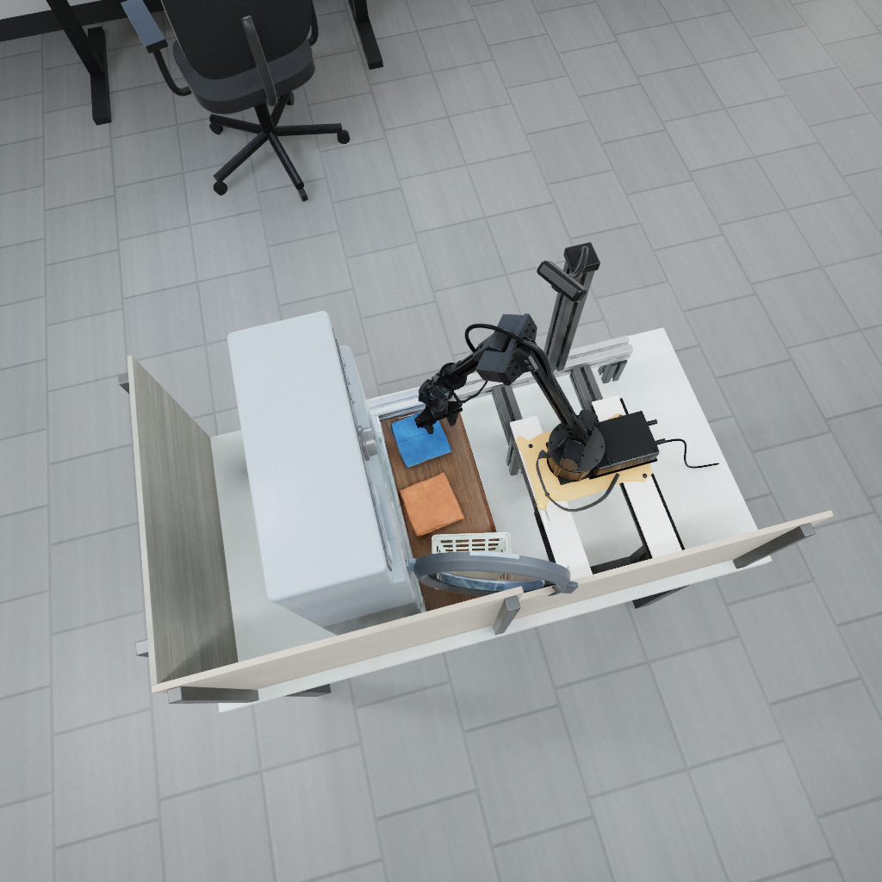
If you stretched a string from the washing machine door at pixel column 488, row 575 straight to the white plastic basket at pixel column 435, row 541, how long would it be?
I get 0.181 metres.
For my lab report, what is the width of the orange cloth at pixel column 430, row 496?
Maybe 0.101 metres.
